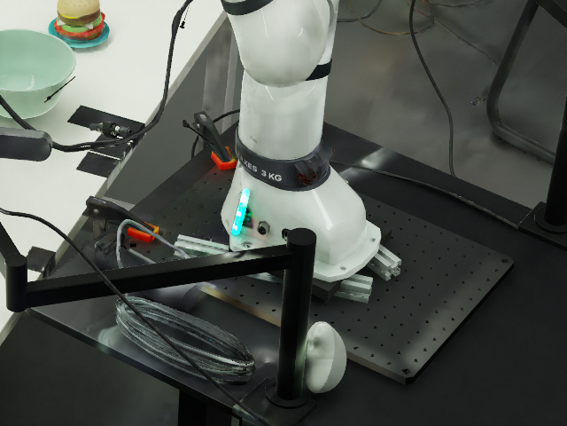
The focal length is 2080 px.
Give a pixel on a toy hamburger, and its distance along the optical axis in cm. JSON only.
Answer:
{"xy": [90, 19], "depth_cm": 327.7}

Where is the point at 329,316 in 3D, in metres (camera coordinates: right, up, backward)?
(0.060, -0.136, -2.740)

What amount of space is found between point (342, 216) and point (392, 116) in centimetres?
186.4

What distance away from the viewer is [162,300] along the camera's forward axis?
9.005ft

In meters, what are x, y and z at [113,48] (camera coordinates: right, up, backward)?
(-0.270, 0.261, -3.301)

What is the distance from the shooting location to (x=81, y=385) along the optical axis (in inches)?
150.42

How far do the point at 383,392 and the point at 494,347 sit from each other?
0.181 meters

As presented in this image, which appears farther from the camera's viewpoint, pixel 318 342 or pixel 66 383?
pixel 66 383

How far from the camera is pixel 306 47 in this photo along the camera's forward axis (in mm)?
2534

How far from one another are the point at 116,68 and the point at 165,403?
79.4 centimetres

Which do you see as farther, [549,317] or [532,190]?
[532,190]

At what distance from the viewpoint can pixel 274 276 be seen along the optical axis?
2.787 m

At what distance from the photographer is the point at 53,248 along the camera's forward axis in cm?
289.3

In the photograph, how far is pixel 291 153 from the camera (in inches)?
106.63

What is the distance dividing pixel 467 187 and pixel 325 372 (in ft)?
1.726

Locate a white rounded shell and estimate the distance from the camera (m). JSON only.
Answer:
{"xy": [325, 376], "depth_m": 2.586}

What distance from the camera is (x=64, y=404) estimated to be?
377.7 centimetres

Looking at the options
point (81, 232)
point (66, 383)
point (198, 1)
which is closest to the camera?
point (198, 1)

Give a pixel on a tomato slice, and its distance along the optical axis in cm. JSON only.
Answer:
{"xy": [61, 31], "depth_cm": 328.5}

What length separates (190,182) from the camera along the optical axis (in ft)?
9.742
